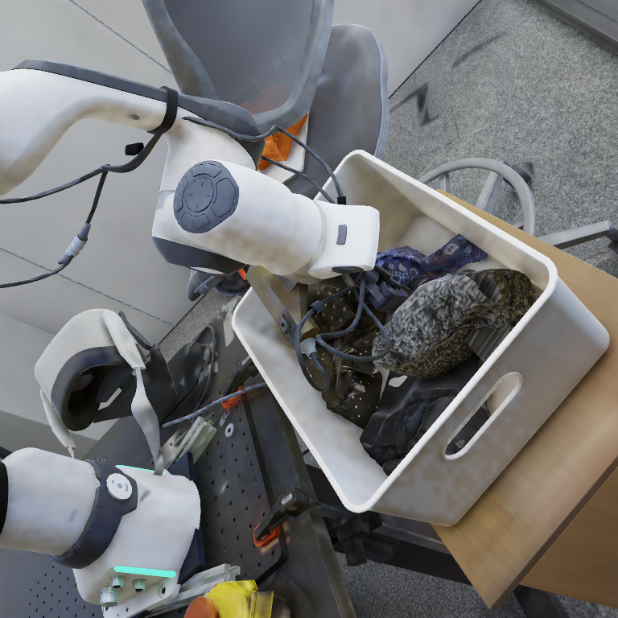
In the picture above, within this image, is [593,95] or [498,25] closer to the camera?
[593,95]

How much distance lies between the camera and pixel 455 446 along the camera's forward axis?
0.688 meters

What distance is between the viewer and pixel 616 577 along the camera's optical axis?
2.314 feet

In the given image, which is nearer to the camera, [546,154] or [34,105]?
[34,105]

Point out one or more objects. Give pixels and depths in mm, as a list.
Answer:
- headset [99, 352]: 902 mm

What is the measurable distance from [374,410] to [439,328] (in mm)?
176

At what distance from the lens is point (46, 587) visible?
3.536 ft

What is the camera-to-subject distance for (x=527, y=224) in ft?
4.270

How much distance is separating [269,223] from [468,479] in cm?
32.3

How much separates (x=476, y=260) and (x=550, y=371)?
0.228 m

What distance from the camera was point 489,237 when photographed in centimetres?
63.7

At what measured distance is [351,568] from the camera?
1.603 metres

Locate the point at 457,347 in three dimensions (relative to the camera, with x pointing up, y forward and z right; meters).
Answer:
(-0.044, 0.712, 0.170)

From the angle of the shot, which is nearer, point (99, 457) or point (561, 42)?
point (99, 457)

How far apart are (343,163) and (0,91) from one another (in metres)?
0.424

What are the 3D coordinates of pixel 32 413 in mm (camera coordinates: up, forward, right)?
(-400, 2387, -1062)

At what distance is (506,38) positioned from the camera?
2.026 meters

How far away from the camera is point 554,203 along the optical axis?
63.43 inches
